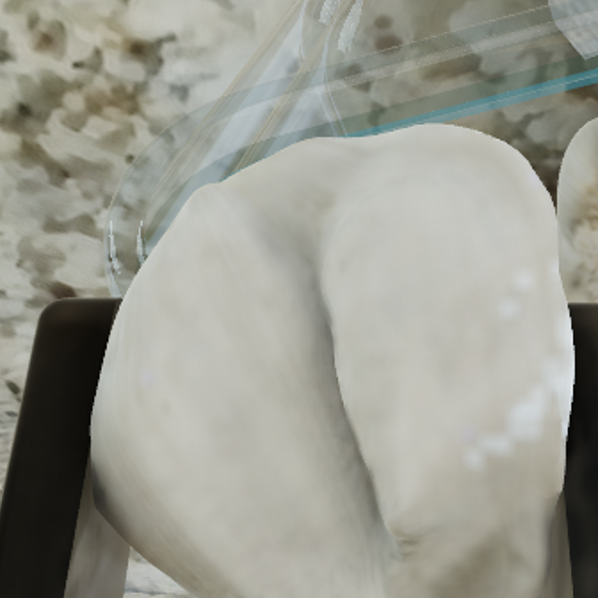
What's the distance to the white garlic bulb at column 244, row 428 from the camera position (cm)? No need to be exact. approx. 11cm
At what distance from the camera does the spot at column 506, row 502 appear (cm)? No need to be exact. approx. 11cm
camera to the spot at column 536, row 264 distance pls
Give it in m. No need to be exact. approx. 0.11m
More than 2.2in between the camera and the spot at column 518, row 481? yes
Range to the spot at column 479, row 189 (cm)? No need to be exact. approx. 11cm
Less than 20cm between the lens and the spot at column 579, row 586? yes
